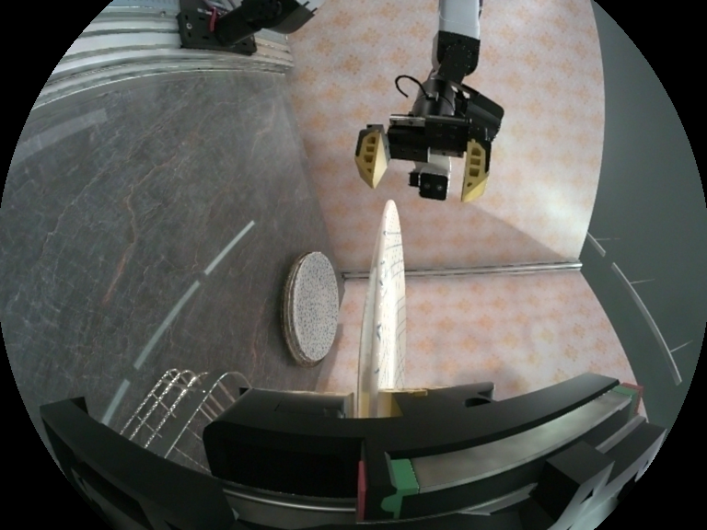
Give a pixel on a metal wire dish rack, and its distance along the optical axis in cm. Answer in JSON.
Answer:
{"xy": [205, 385], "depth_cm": 15.3}

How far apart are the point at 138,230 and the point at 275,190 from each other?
11.96 inches

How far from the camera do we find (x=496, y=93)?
459mm

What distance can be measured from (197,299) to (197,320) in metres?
0.027

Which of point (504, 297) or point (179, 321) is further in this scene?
point (504, 297)

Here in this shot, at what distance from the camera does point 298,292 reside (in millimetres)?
487

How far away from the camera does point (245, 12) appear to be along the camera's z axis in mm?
193

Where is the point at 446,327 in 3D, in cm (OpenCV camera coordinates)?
(27.1, 18.0, 66.5)

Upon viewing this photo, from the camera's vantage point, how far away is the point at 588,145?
0.442 m

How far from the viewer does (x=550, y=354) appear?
19.15 inches

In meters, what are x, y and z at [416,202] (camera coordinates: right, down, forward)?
(0.190, -0.187, 0.710)

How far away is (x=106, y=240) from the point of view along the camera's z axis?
0.491ft

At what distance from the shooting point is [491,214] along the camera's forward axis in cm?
67.6

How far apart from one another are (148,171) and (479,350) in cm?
76.0

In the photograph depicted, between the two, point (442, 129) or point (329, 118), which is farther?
point (329, 118)

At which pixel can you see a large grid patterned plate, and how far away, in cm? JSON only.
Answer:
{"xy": [382, 342], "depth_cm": 15.7}

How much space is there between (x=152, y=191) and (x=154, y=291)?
110mm

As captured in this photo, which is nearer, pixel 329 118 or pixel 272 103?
pixel 272 103

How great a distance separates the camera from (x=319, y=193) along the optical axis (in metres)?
0.752
